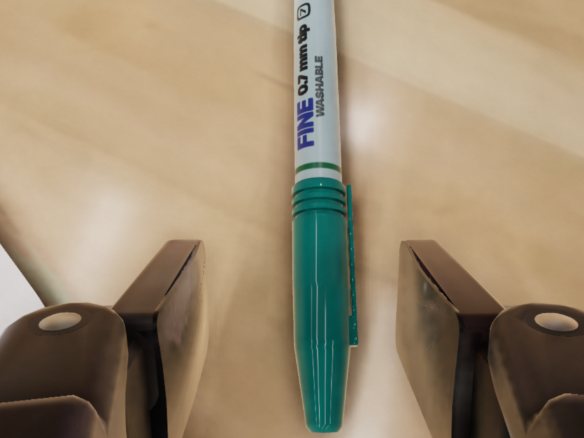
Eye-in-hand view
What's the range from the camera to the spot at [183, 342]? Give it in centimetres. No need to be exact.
It's 7 cm away.

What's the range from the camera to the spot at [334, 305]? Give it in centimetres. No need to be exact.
It's 11 cm away.

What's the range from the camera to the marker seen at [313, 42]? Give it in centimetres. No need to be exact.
It's 13 cm away.

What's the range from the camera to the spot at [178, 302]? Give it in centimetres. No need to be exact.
It's 7 cm away.

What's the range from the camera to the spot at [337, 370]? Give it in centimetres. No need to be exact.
It's 11 cm away.

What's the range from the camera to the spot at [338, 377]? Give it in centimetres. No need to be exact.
It's 11 cm away.

